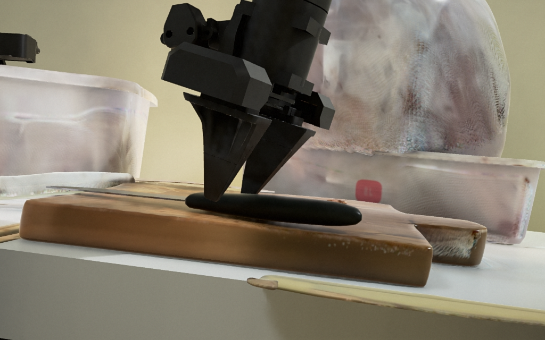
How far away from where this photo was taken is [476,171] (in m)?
0.67

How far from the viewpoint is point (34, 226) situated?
41.4cm

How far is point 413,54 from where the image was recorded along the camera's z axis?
2.066 ft

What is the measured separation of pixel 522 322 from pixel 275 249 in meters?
0.16

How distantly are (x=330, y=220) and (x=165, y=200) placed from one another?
173mm

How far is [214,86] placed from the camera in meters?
0.35

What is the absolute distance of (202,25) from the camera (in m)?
0.42

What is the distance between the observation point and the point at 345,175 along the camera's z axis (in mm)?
720

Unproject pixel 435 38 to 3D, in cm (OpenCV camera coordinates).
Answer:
(17.9, -14.5, 63.0)

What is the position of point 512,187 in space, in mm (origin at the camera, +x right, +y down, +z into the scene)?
(277, 20, 664)

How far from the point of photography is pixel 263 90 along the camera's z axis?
1.202 feet

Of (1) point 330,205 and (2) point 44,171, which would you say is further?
(2) point 44,171

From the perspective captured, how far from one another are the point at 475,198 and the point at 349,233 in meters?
0.32

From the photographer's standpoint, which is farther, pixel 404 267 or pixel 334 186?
pixel 334 186

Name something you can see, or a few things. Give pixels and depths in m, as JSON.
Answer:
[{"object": "black handled knife", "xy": [324, 213], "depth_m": 0.408}]

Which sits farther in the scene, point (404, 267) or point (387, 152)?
point (387, 152)

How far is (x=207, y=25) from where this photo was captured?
0.42 m

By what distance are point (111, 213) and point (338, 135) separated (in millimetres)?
345
